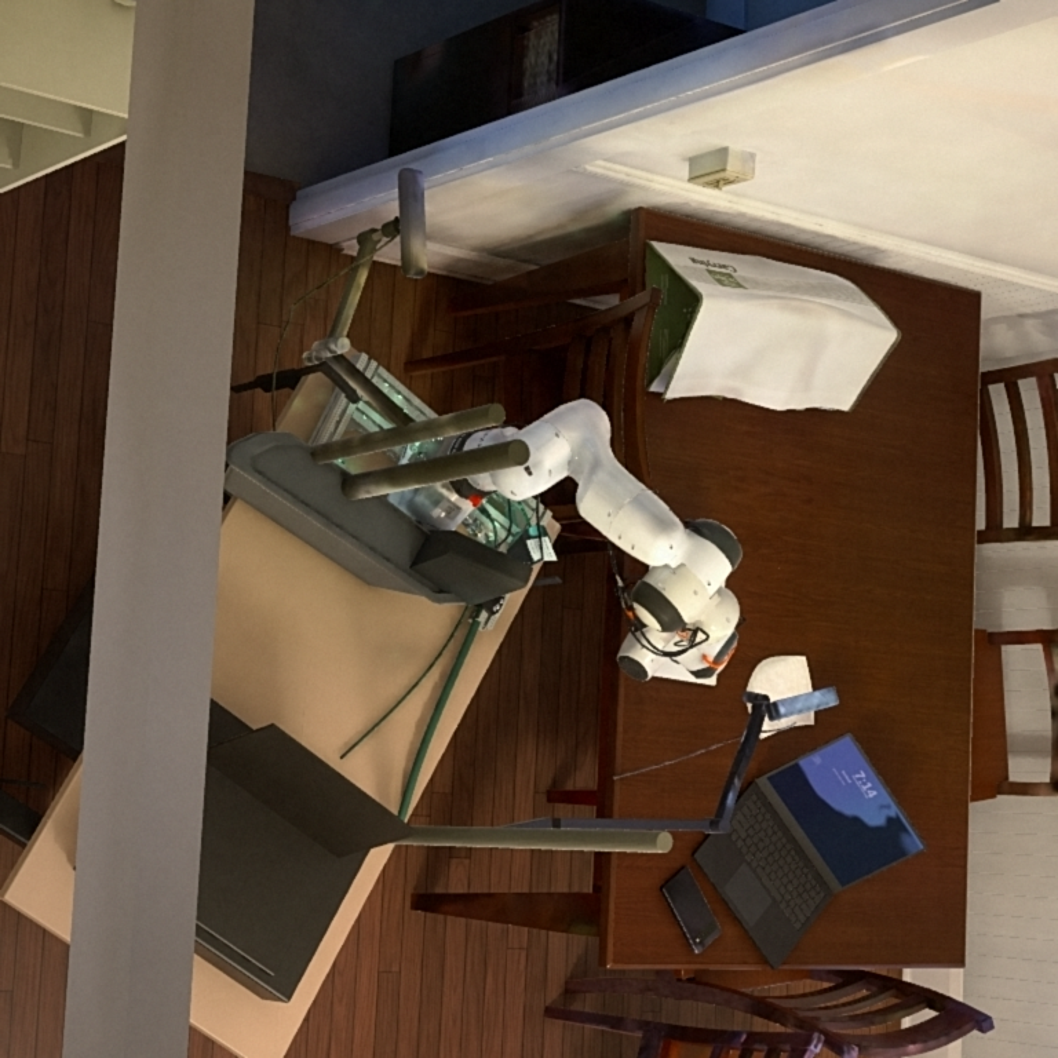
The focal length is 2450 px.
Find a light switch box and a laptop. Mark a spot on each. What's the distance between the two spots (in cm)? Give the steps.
Light switch box: pixel (710, 171), depth ~ 459.1 cm
Laptop: pixel (846, 803), depth ~ 502.6 cm
Gap in the image plane ~ 127.4 cm
Depth gap = 502.6 - 459.1 = 43.5 cm
Distance = sqrt(gap in the image plane**2 + depth gap**2) = sqrt(127.4**2 + 43.5**2) = 134.6 cm
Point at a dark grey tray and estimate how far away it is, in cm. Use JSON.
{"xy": [340, 536], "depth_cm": 426.6}
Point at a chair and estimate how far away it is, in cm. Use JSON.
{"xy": [911, 1043], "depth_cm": 501.3}
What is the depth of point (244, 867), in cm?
417.1
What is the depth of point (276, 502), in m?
4.26
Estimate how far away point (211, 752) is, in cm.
411.4
